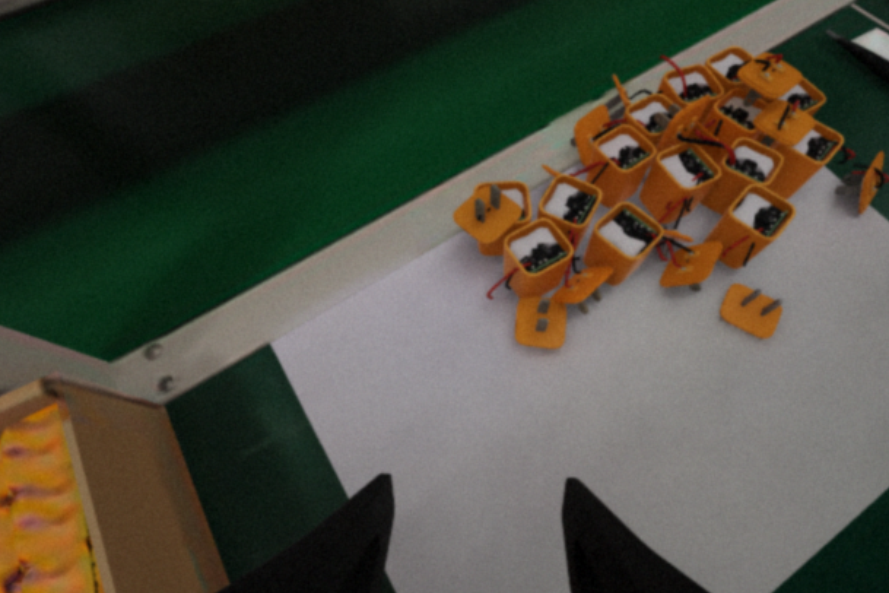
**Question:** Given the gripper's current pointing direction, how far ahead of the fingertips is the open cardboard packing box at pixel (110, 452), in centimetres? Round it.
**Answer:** 5

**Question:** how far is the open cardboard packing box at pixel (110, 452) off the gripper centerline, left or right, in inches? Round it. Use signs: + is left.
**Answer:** +6

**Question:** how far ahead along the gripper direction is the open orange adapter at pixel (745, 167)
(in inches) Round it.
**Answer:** 8

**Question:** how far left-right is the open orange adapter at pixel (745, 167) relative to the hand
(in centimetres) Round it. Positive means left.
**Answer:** -16

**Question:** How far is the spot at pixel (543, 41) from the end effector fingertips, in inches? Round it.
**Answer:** 16

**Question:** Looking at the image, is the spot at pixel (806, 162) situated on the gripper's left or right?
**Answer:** right

